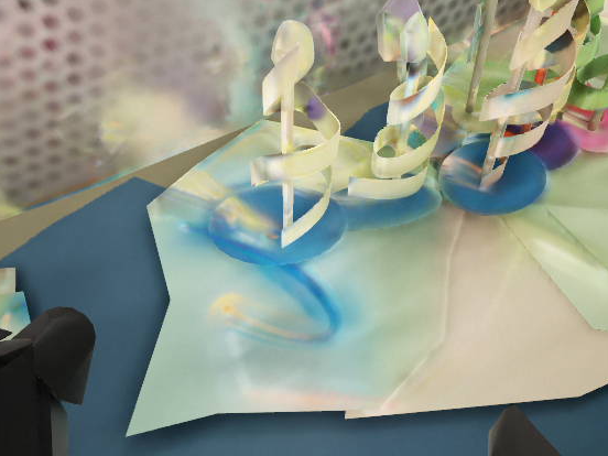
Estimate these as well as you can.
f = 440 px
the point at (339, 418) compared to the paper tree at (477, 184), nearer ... point at (339, 418)
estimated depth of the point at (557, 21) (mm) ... 148
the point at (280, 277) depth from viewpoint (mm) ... 208
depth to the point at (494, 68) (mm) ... 278
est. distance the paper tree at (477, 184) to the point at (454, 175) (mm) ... 12
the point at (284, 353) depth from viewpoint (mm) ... 187
